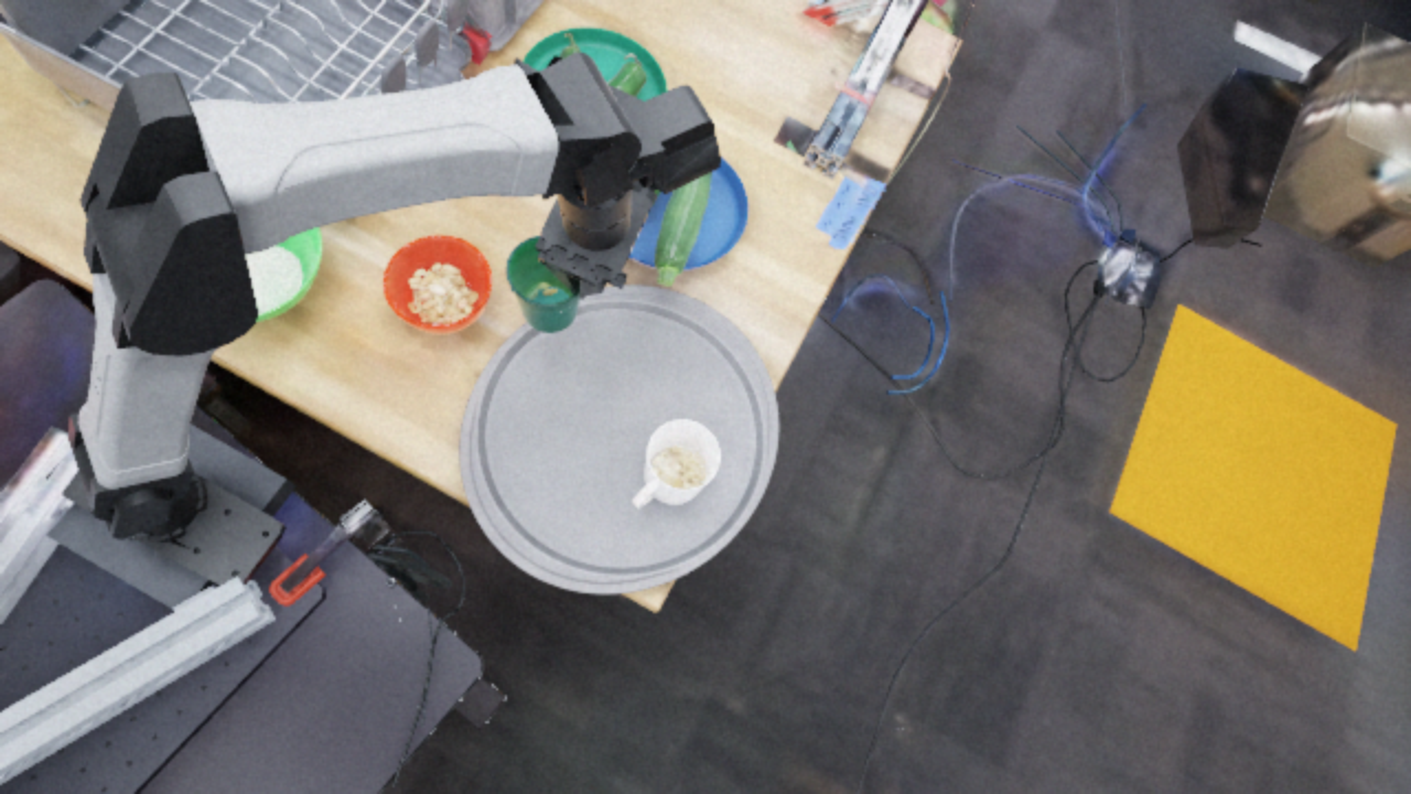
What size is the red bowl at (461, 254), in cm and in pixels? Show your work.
True size ≈ 11.0 cm
Edges: (383, 284), (491, 284)
Size in the image = 491 - 383 = 108 px
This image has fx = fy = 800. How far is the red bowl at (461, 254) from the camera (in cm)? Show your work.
Distance from the camera = focal length · true size / size in the image = 800 · 11.0 / 108 = 81.5 cm
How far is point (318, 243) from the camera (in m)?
0.824
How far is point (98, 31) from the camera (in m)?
0.885
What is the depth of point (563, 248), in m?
0.668
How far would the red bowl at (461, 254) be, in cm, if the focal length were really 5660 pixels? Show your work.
Distance from the camera = focal length · true size / size in the image = 5660 · 11.0 / 108 = 576.5 cm
